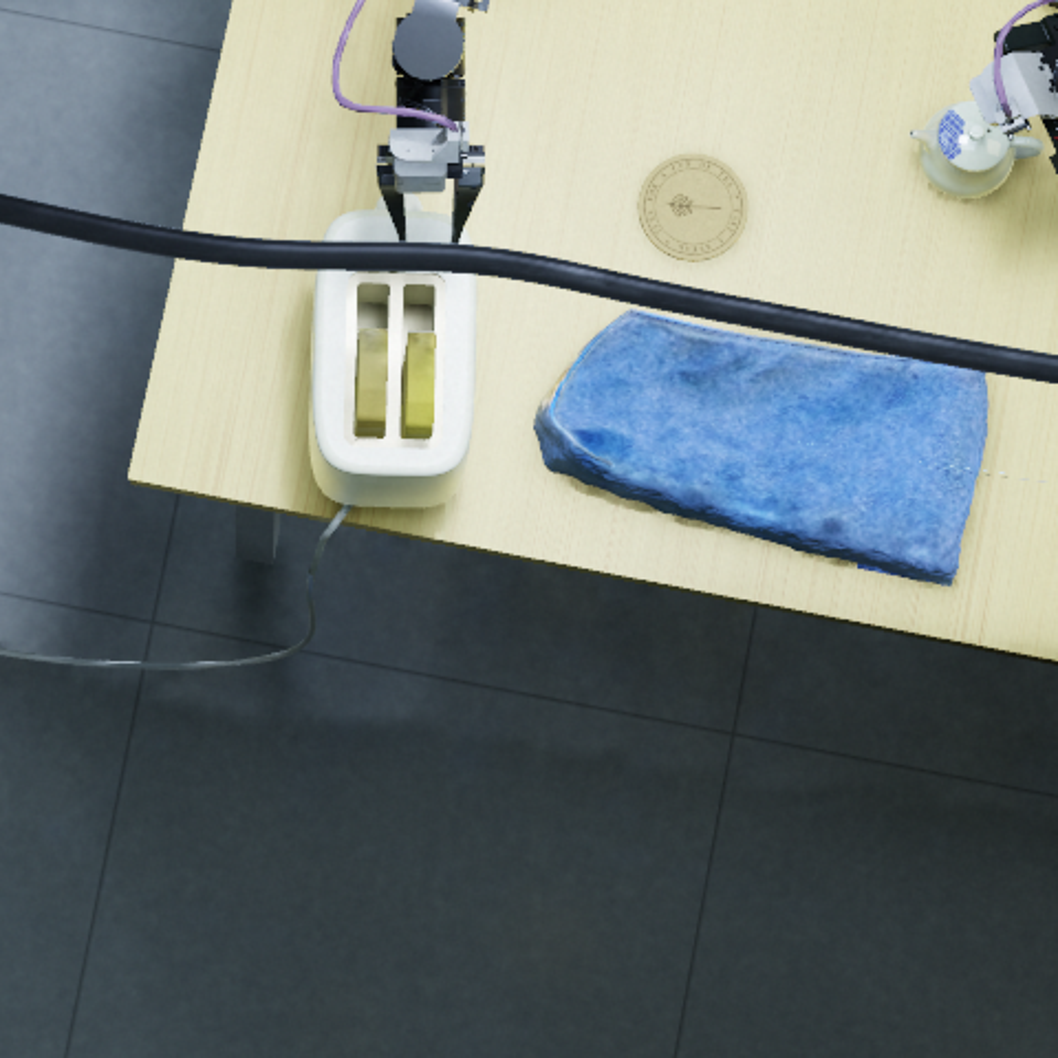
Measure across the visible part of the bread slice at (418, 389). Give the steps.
Actual size ≈ 9.0 cm
Edge pixels: (416, 438), (421, 330)
Size in pixels = √((421 - 416)² + (438 - 330)²) = 108 px
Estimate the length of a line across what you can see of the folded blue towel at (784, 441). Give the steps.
Actual size ≈ 37.9 cm
Edge pixels: (546, 392), (974, 481)
Size in pixels = √((974 - 546)² + (481 - 392)²) = 437 px
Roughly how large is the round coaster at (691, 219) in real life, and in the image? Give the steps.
Actual size ≈ 9.7 cm
Edge pixels: (637, 208), (747, 208)
Size in pixels = 747 - 637 = 110 px
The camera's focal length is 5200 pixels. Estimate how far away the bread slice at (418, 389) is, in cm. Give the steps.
Depth = focal length · actual size / size in pixels = 5200 · 9.0 / 108 = 433.3 cm
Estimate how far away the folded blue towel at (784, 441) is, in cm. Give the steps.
Depth = focal length · actual size / size in pixels = 5200 · 37.9 / 437 = 451.0 cm
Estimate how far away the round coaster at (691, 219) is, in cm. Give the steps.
Depth = focal length · actual size / size in pixels = 5200 · 9.7 / 110 = 458.5 cm
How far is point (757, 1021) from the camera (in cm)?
522.5
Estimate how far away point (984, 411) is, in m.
4.537
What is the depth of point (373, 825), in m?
5.251
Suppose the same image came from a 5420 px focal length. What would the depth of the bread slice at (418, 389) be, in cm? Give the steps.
Depth = focal length · actual size / size in pixels = 5420 · 9.0 / 108 = 451.7 cm
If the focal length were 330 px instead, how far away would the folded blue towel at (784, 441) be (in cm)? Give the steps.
Depth = focal length · actual size / size in pixels = 330 · 37.9 / 437 = 28.6 cm
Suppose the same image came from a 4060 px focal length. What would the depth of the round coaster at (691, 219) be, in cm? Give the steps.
Depth = focal length · actual size / size in pixels = 4060 · 9.7 / 110 = 358.0 cm
